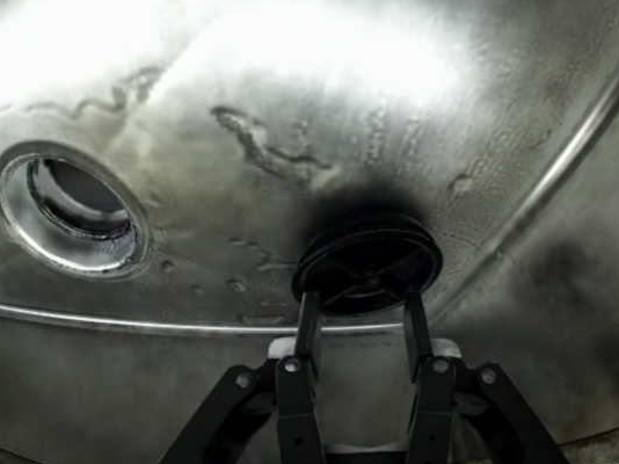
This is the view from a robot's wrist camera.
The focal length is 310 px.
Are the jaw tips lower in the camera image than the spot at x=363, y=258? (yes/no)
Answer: Yes
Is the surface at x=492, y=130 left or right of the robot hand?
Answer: Right
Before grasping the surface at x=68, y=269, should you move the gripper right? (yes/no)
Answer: No
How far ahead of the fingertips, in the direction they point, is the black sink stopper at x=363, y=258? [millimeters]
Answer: 29mm
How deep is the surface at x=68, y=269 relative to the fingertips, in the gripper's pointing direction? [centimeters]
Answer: 0.9cm
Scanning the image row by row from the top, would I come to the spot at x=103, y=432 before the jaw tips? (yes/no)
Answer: No
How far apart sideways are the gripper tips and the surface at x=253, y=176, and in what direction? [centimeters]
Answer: 4.7cm to the left
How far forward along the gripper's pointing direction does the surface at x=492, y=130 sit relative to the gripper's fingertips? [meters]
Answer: 0.018m
